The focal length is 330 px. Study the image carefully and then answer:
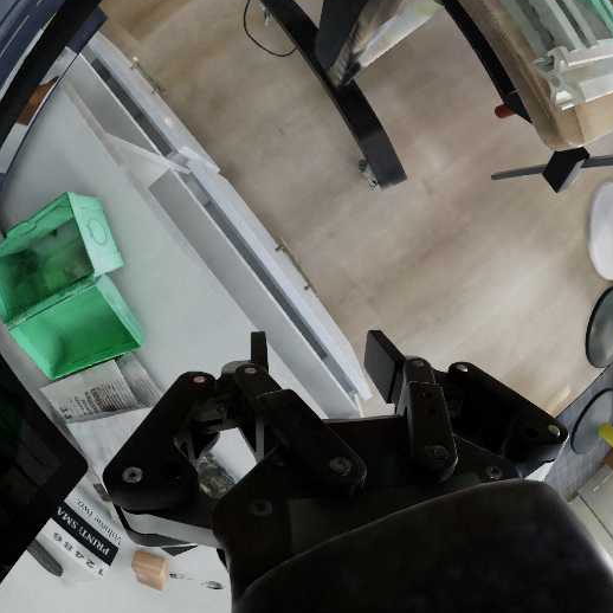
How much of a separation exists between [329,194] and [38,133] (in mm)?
708

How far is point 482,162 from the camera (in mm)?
828

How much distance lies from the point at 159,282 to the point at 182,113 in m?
0.738

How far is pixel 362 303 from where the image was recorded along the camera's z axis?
36.17 inches

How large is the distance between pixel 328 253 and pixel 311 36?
0.571m

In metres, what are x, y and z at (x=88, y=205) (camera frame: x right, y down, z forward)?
(-0.187, -0.089, 0.232)

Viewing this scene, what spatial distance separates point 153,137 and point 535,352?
53.49 inches

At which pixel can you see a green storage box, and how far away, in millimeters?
(58, 326), 278 millimeters

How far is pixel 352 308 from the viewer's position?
3.022 feet

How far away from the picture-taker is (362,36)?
40.7 cm

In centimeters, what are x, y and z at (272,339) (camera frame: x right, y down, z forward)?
(-5.3, 5.2, 51.7)

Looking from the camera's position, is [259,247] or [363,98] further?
[363,98]

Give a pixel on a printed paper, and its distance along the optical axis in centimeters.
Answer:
(101,399), 29.4 centimeters

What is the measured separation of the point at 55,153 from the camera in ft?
0.795

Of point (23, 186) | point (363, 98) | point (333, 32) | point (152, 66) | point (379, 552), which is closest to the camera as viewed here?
point (379, 552)

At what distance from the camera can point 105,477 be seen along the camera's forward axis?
0.060 meters

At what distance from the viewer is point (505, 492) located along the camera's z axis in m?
0.037

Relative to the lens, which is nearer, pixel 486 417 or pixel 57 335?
pixel 486 417

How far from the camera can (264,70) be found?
0.746 meters
